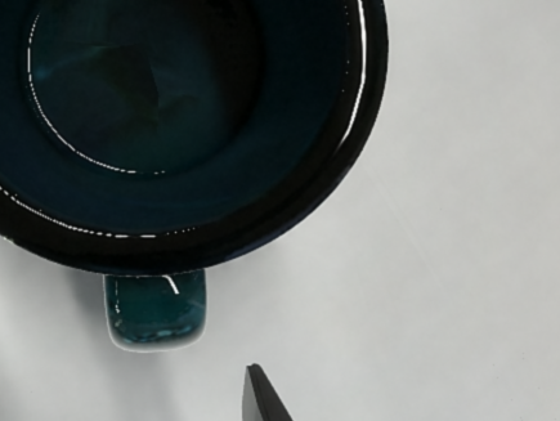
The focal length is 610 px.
please estimate depth for the dark green cup @ x=99, y=8
[1] 19 millimeters
[2] 40 millimeters
[3] 188 millimeters
[4] 87 millimeters
[3]
Can you tell how far the surface at x=516, y=56 is from the camera?
[1] 54 millimeters
[2] 497 millimeters
[3] 237 millimeters
[4] 113 millimeters
[3]
What's the camera depth reading for the surface at x=510, y=285?
[1] 470 millimeters
[2] 256 millimeters
[3] 863 millimeters
[2]
